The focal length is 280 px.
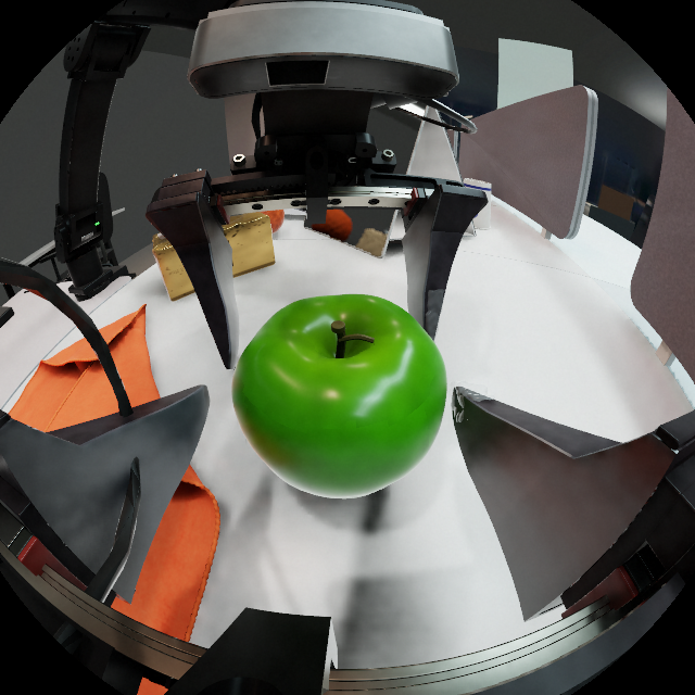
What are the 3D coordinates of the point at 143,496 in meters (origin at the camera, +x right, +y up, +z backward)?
(-0.055, -0.040, -0.056)

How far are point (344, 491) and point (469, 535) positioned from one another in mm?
70

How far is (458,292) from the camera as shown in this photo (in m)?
0.27

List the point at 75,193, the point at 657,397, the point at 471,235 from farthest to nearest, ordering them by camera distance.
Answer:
the point at 471,235
the point at 75,193
the point at 657,397

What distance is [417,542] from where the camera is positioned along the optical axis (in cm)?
10.0

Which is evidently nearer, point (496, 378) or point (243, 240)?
point (496, 378)

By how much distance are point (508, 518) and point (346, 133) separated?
0.15 metres

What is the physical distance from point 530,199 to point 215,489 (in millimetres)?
761

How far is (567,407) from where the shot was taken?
14.9 centimetres

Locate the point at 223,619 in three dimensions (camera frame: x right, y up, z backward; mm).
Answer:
(-50, -110, -69)

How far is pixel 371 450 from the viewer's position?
7.2 centimetres

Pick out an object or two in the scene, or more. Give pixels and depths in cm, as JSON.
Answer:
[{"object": "green apple", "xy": [306, 416], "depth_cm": 7.2}]

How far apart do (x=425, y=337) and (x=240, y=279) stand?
0.26 metres

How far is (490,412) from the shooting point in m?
0.07

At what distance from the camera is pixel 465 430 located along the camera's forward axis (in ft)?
0.26

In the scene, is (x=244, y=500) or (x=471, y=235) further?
(x=471, y=235)

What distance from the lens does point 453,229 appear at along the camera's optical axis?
0.12 meters

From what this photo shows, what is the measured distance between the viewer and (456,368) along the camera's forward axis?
0.598ft
